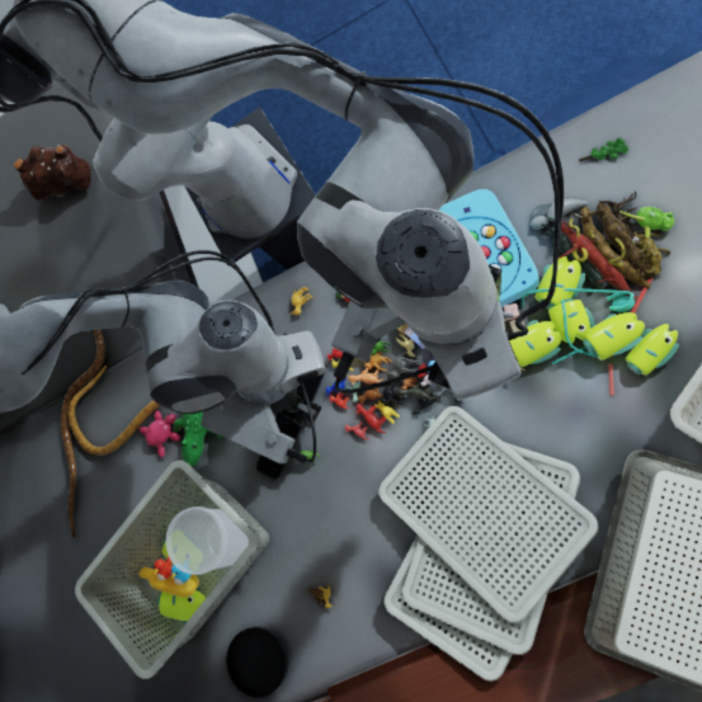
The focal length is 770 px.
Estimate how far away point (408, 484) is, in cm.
113.5
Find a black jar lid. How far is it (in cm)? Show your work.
Position in the image: (254, 645)
Opposite edges: (233, 637), (281, 685)
Size in the image = √((281 - 233)² + (685 - 637)²) = 68 px
Physical size ≈ 9.8 cm
Distance = focal length · physical size / size in the image = 770 · 9.8 / 68 = 111.0 cm
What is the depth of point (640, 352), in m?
1.068
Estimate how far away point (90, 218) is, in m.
1.515
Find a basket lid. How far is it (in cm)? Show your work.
Position in the image: (579, 542)
Opposite edges: (411, 449), (560, 577)
Size in the image = √((560 - 411)² + (577 - 449)²) = 196 px
Physical size ≈ 26.0 cm
Distance = focal length · physical size / size in the image = 770 · 26.0 / 196 = 102.1 cm
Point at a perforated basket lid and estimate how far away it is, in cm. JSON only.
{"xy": [490, 668], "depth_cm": 101.8}
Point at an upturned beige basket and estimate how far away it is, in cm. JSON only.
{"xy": [598, 632], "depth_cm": 95.4}
